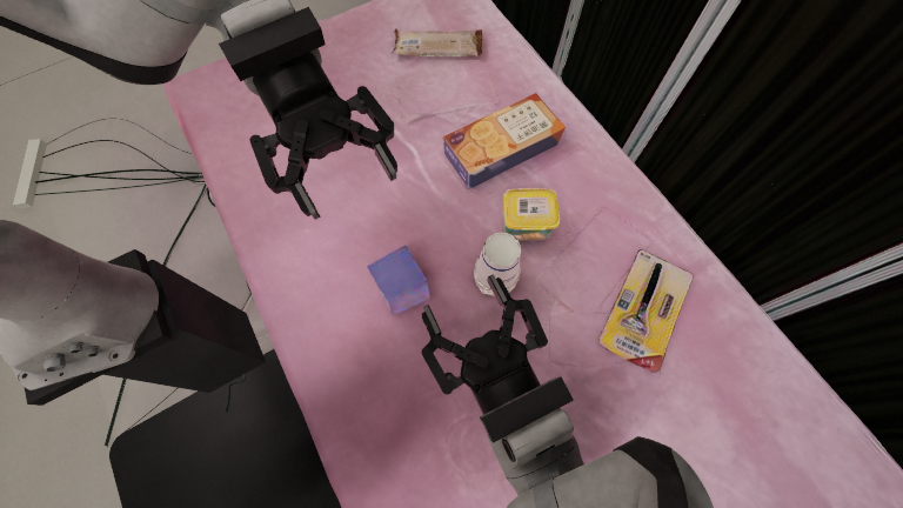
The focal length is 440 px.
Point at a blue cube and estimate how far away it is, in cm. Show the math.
Location: (413, 285)
Opposite edges: (380, 291), (420, 269)
Span in pixels = √((420 − 380)² + (291 − 269)²) = 46 px
True span ≈ 6.8 cm
Depth = focal length × true span ÷ span in pixels = 440 × 6.8 ÷ 46 = 65.0 cm
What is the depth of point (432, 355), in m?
0.507
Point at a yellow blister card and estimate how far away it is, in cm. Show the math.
Location: (653, 302)
Opposite edges: (617, 297), (675, 324)
Span in pixels = √((675 − 617)² + (324 − 297)²) = 64 px
True span ≈ 9.7 cm
Depth = focal length × true span ÷ span in pixels = 440 × 9.7 ÷ 64 = 66.7 cm
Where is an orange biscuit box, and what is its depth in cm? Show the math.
Location: (488, 153)
Opposite edges: (452, 164), (553, 114)
Span in pixels = √((553 − 452)² + (164 − 114)²) = 113 px
True span ≈ 20.5 cm
Depth = focal length × true span ÷ span in pixels = 440 × 20.5 ÷ 113 = 79.8 cm
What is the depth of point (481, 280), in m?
0.696
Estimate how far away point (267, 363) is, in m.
1.237
